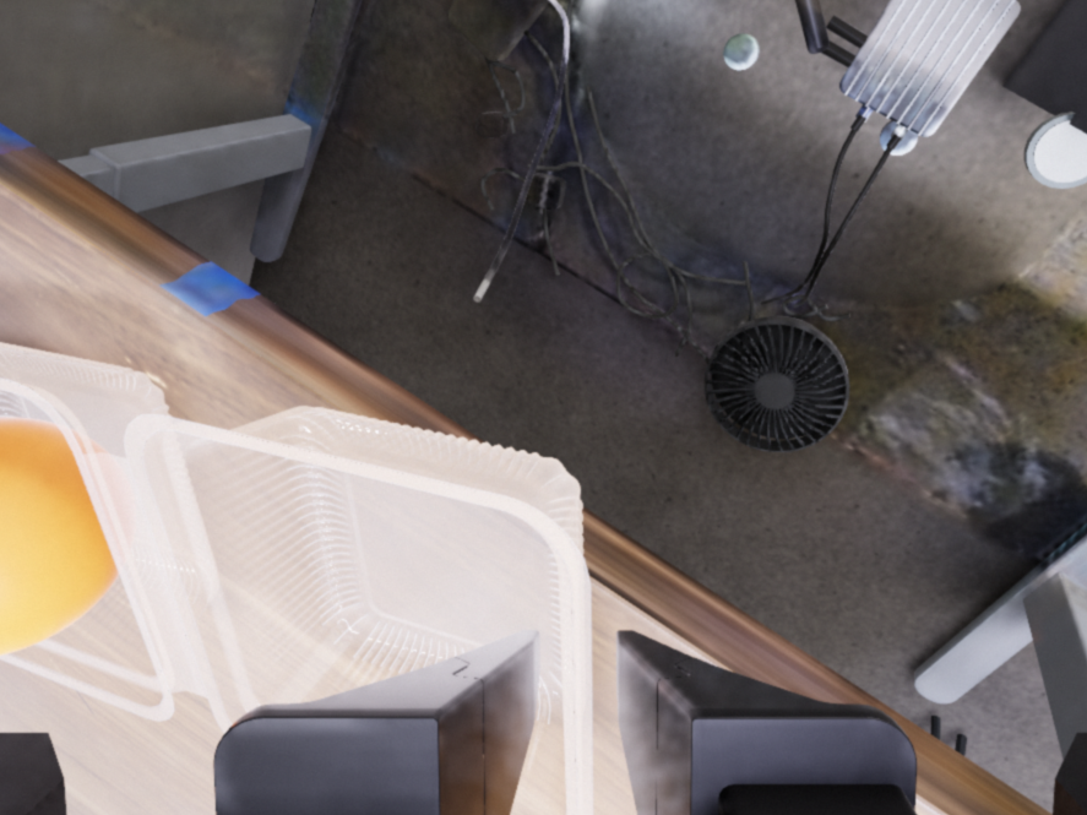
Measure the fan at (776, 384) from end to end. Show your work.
Real size ≈ 20.7 cm
Endpoints: (704, 384), (848, 384)
Apparent size = 848 − 704 = 144 px
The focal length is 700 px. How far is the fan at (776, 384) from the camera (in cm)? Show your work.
Depth = focal length × real size ÷ apparent size = 700 × 20.7 ÷ 144 = 100.6 cm
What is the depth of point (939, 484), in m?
1.084
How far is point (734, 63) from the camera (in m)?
0.643
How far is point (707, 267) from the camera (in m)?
1.073
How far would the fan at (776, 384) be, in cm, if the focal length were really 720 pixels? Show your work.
Depth = focal length × real size ÷ apparent size = 720 × 20.7 ÷ 144 = 103.5 cm
